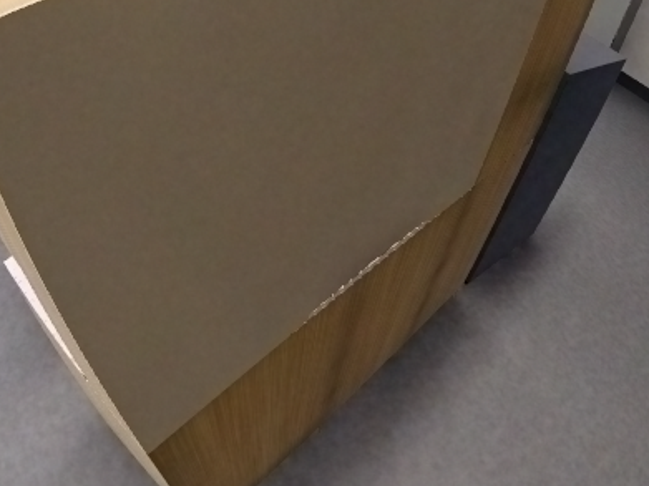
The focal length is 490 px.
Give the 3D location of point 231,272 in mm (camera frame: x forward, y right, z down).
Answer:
(423, -81, 25)

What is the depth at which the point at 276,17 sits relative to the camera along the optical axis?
0.290 m

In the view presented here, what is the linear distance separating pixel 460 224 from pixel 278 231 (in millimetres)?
598

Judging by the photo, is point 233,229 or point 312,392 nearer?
point 233,229

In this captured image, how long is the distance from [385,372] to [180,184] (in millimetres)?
1053

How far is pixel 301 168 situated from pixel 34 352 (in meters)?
1.158

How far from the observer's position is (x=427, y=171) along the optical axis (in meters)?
0.648

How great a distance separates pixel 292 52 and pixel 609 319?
1.581m

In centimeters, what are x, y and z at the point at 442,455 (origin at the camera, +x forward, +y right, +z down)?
(111.1, 29.5, 51.9)

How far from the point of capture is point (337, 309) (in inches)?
27.17

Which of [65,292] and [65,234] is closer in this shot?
[65,234]

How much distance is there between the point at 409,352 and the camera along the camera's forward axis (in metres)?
1.312

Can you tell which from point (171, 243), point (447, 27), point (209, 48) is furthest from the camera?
point (447, 27)

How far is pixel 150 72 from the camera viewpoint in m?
0.245

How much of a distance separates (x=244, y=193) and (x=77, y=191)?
0.146m

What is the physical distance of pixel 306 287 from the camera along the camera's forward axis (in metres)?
0.564

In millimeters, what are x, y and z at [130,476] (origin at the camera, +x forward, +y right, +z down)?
(993, -463, 529)

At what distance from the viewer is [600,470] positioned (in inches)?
43.46

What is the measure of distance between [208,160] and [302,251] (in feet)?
0.665

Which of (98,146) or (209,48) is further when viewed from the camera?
(209,48)

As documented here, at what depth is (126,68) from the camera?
0.232 metres

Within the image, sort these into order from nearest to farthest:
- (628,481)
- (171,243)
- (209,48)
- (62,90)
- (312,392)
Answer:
(62,90) → (209,48) → (171,243) → (312,392) → (628,481)

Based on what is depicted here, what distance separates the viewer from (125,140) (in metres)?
0.258
